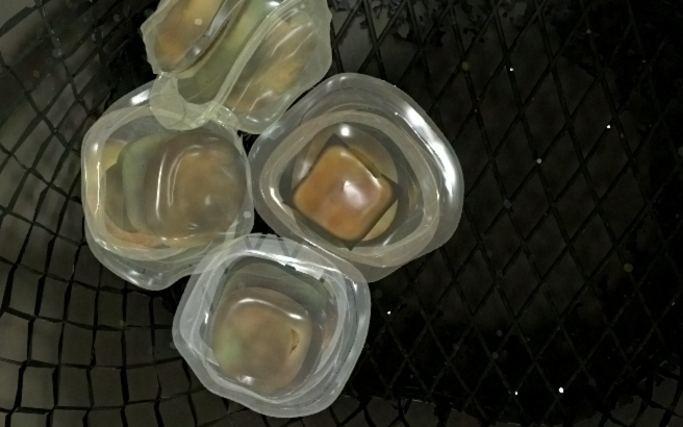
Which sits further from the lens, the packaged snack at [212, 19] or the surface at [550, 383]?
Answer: surface at [550, 383]
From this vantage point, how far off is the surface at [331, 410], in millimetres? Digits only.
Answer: 299
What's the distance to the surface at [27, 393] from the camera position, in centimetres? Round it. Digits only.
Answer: 32
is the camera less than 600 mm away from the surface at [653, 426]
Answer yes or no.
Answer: yes
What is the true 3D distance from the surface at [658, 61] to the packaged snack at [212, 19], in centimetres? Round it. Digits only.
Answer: 10
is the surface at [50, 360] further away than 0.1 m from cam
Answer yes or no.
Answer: yes
